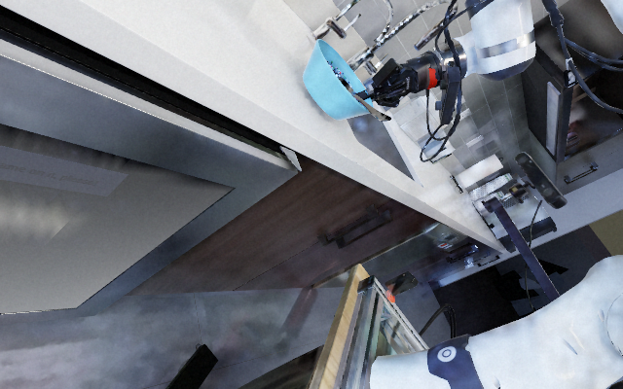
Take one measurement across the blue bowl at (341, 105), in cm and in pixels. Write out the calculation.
Real size ~ 14.4 cm
Edges: (310, 54), (356, 116)
Size in pixels = sqrt((356 - 310)**2 + (116 - 54)**2) = 77 px
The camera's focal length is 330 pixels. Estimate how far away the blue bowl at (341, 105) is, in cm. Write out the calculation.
Depth = focal length * real size / size in pixels = 330 * 14.4 / 77 = 61.7 cm
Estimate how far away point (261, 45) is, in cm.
60.1
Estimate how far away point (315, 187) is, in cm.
75.5
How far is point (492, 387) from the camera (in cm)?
37.9
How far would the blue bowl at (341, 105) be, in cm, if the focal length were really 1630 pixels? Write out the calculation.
Depth = focal length * real size / size in pixels = 1630 * 14.4 / 77 = 304.8 cm
